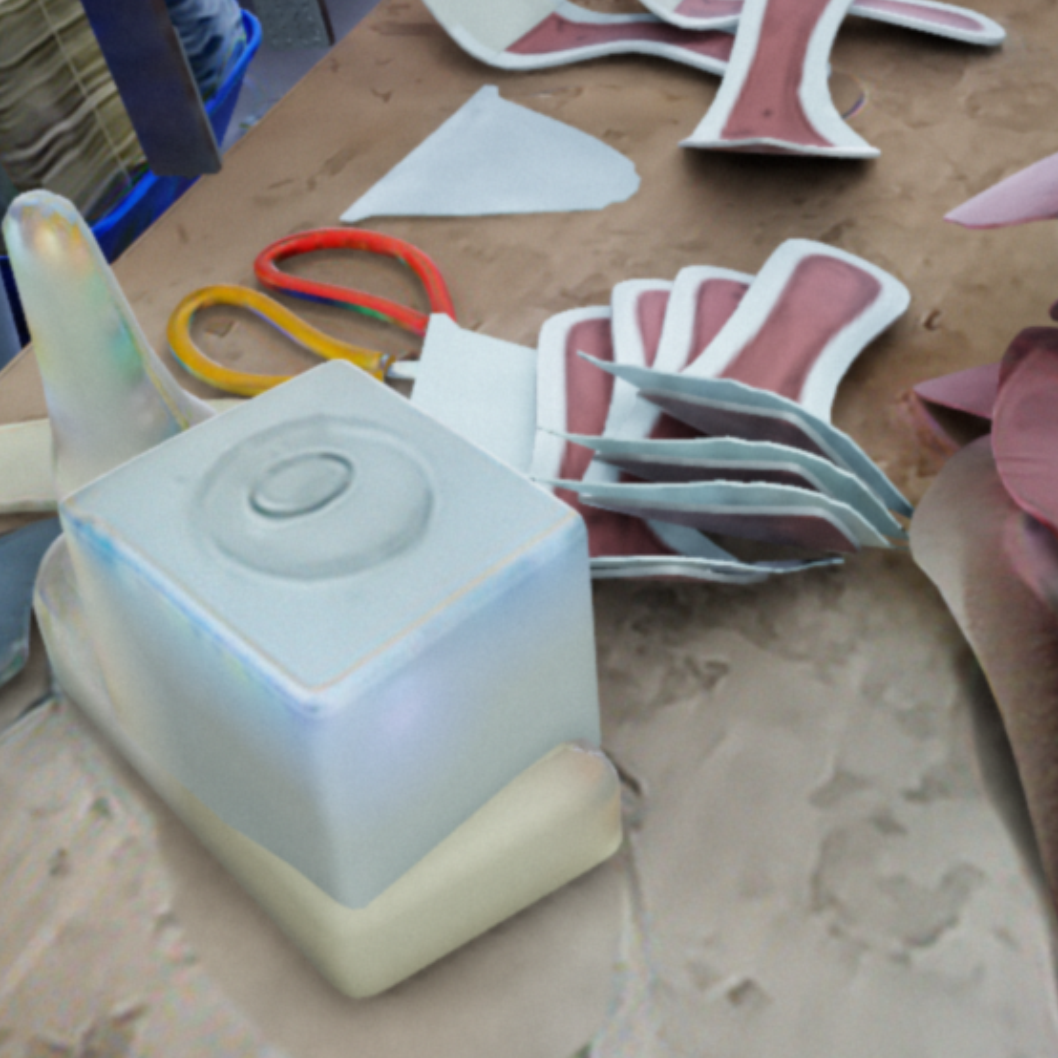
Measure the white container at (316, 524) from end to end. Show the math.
True span ≈ 15.9 cm
Opposite edges: (213, 418), (509, 916)
Span in the image = √((509 - 213)² + (916 - 418)²) = 579 px
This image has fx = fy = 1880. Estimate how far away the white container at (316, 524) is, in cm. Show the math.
Depth = focal length · true span / span in the image = 1880 · 15.9 / 579 = 51.6 cm
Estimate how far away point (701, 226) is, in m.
0.81
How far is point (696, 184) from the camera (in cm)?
84.1
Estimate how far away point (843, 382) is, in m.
0.71
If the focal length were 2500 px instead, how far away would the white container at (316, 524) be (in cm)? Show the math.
Depth = focal length · true span / span in the image = 2500 · 15.9 / 579 = 68.7 cm
